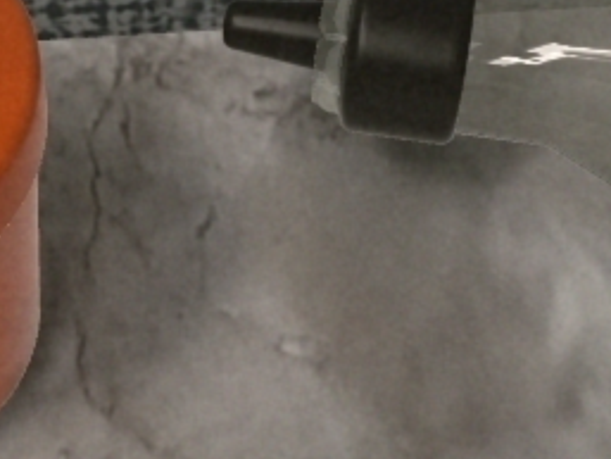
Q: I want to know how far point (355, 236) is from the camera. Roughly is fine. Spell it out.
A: Eleven inches
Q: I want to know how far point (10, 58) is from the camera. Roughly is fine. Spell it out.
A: Eight inches
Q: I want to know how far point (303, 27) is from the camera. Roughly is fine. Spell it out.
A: Ten inches
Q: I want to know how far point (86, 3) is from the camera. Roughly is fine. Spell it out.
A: Thirteen inches
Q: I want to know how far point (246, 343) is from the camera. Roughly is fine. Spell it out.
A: Ten inches
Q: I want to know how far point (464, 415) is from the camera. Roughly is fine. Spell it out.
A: Ten inches
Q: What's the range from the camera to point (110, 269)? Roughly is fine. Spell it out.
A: Ten inches
